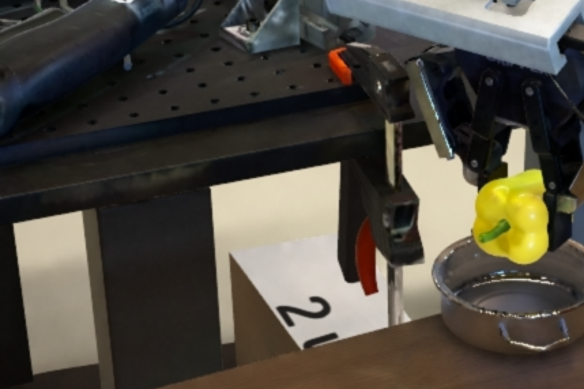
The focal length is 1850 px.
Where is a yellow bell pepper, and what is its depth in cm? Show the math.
Pixel: (522, 214)
Endpoints: (510, 176), (510, 259)
Size in the image = 259 - 176 = 83 px
Real size: about 4.7 cm
Distance = focal length * real size / size in the image = 1850 * 4.7 / 83 = 104.8 cm
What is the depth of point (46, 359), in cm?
229.8
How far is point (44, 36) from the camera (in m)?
1.095
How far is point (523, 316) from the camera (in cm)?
102.3
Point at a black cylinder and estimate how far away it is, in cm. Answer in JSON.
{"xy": [56, 70], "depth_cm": 108.2}
